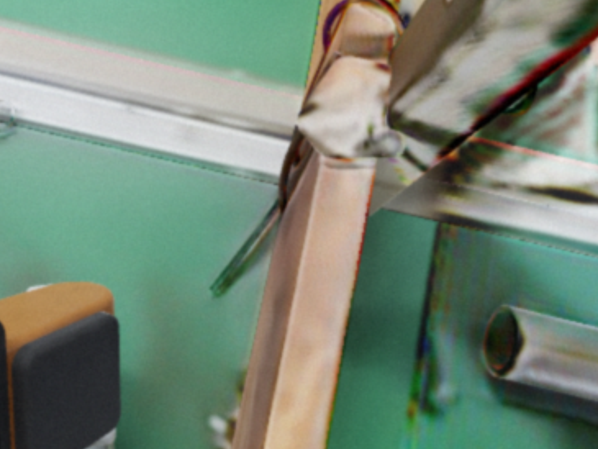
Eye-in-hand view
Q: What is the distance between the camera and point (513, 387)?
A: About 29.1 cm
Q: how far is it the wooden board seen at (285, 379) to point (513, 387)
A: About 14.4 cm
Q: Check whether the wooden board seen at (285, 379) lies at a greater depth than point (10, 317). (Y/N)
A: Y
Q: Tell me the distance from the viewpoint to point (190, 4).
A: About 30.4 cm
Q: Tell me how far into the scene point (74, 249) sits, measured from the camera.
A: About 26.9 cm
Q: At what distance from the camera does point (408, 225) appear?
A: About 29.8 cm
